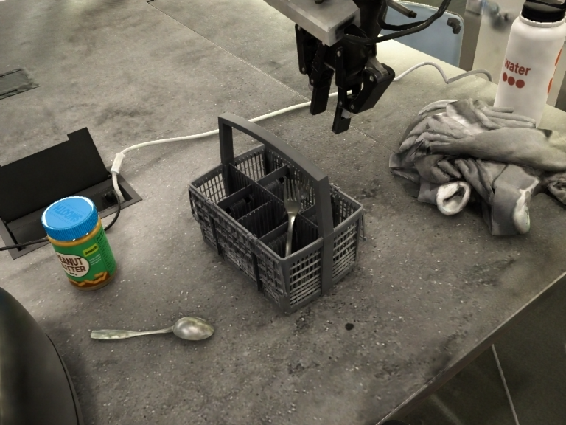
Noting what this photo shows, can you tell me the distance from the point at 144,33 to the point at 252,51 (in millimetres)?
339

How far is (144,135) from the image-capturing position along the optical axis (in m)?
1.127

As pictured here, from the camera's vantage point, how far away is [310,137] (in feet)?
3.563

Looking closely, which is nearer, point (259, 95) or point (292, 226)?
point (292, 226)

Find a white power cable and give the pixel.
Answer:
(113,170)

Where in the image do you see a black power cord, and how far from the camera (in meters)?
(112,197), 0.989 meters

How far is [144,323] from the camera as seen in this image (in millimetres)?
762

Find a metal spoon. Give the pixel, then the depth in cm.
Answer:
(190, 325), 73.1 cm

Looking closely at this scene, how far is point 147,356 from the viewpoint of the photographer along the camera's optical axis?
0.721 metres

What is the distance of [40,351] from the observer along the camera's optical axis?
1.938ft

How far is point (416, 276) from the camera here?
2.621 ft

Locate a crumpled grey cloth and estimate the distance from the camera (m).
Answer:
(458,161), 0.880 m

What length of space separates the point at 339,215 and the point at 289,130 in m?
0.370

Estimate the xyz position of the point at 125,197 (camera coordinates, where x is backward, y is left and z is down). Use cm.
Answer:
(-101.5, 29.4, -2.8)

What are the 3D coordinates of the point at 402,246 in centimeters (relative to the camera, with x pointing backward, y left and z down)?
(-84.7, -18.6, 5.2)

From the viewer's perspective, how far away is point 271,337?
0.732m

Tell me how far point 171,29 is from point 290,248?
1.024 metres

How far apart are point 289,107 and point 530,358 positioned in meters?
1.221

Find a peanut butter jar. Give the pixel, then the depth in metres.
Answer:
[83,263], 0.768 metres

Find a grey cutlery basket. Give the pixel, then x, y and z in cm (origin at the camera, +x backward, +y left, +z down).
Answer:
(236, 237), at (-74.6, 6.4, 3.5)

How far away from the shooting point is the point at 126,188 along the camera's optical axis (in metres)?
0.993

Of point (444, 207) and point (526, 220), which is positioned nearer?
point (526, 220)

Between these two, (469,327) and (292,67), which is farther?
(292,67)
